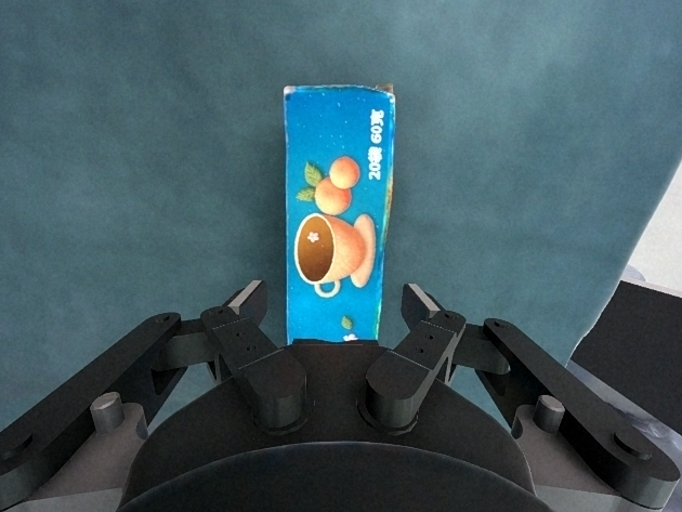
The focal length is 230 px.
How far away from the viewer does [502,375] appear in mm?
94

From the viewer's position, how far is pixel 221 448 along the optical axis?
46 mm

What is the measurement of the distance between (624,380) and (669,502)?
4.66 inches

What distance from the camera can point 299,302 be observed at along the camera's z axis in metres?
0.125

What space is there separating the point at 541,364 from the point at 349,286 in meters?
0.081

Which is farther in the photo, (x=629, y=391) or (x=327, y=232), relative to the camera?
(x=629, y=391)

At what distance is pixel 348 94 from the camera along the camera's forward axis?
0.327 ft

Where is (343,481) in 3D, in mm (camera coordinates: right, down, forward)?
(0, 19, 20)

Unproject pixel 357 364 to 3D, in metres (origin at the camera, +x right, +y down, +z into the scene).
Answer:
(0.005, 0.033, 0.071)

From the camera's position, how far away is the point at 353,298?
0.126 m

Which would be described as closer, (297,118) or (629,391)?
(297,118)

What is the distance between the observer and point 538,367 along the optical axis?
0.071 meters

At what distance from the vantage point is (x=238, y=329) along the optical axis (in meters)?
0.076

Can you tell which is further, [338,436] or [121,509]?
[338,436]

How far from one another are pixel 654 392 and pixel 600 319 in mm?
93

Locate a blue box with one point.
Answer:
(342, 128)

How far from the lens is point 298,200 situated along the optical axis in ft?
0.363
